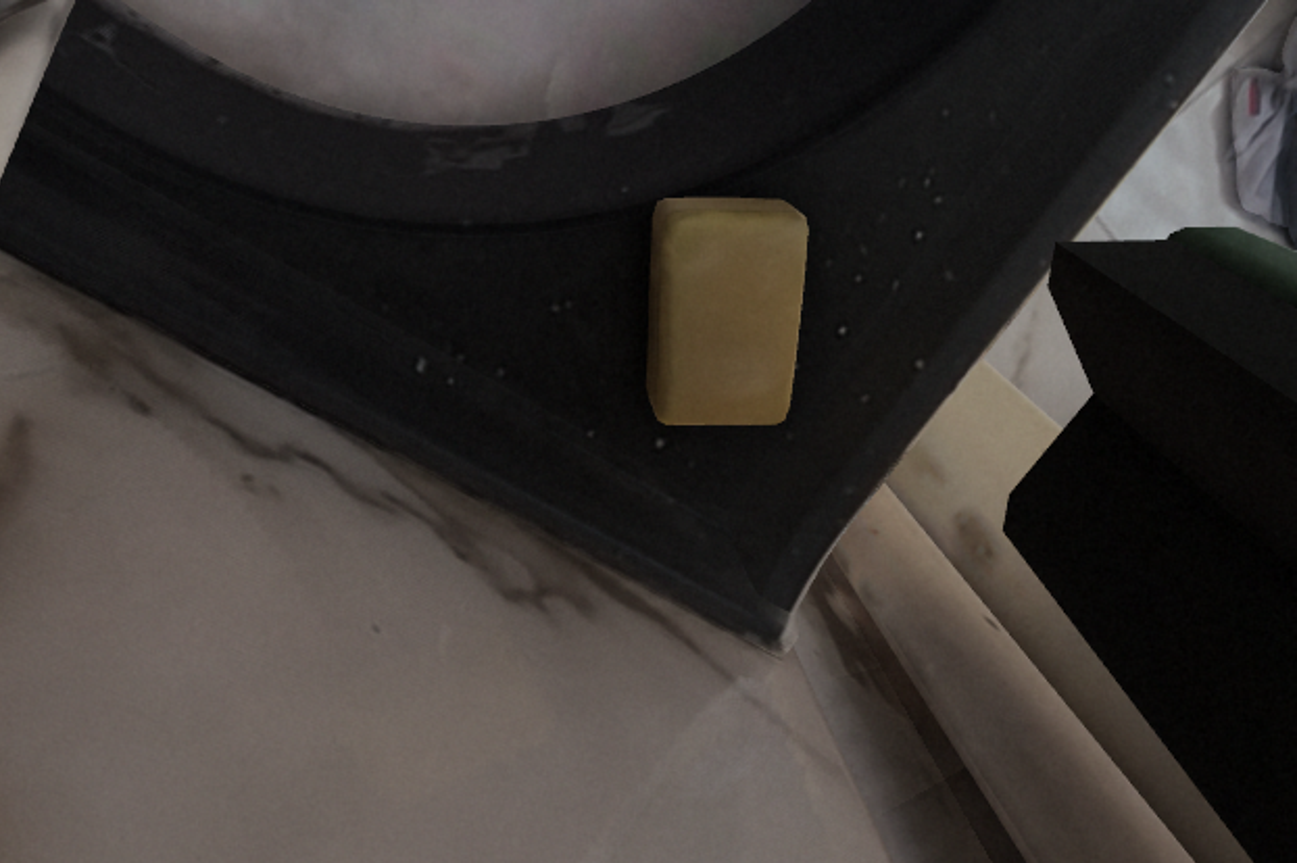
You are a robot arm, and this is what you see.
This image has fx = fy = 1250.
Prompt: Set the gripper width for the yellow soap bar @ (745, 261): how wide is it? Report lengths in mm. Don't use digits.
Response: forty-nine millimetres

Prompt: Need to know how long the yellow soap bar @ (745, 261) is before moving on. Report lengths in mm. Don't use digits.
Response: seventy-four millimetres

